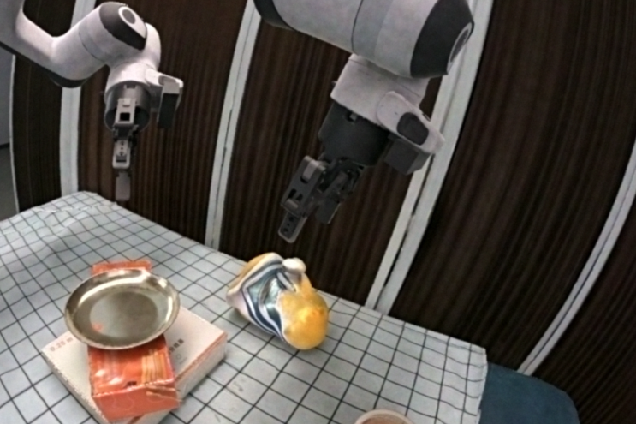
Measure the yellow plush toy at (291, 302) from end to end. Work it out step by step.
Real size ≈ 15.6 cm
Edge pixels: (244, 267), (326, 329)
Size in pixels = √((326 − 244)² + (329 − 267)²) = 103 px
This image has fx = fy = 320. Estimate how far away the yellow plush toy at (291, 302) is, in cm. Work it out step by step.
Distance from the camera = focal length × real size ÷ size in pixels = 320 × 15.6 ÷ 103 = 48.5 cm
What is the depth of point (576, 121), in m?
0.430
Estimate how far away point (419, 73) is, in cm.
19.5
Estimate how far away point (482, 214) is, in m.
0.535
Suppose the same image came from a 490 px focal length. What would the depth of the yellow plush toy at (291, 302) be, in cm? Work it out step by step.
Distance from the camera = focal length × real size ÷ size in pixels = 490 × 15.6 ÷ 103 = 74.2 cm
